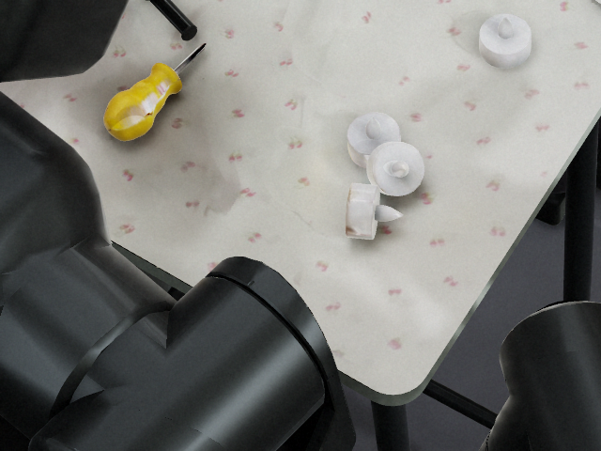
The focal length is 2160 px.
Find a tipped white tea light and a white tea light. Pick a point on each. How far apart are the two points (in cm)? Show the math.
Tipped white tea light: pixel (364, 194), depth: about 144.1 cm
White tea light: pixel (511, 31), depth: about 152.3 cm
Difference in the image plane: about 15.6 cm
Depth difference = 152.3 - 144.1 = 8.2 cm
Total distance = sqrt(difference in the image plane^2 + depth difference^2) = sqrt(15.6^2 + 8.2^2) = 17.6 cm
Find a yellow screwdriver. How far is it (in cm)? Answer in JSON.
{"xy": [128, 118], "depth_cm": 149.3}
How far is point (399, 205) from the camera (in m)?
1.478
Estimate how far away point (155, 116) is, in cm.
151.3
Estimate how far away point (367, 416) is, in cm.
264.3
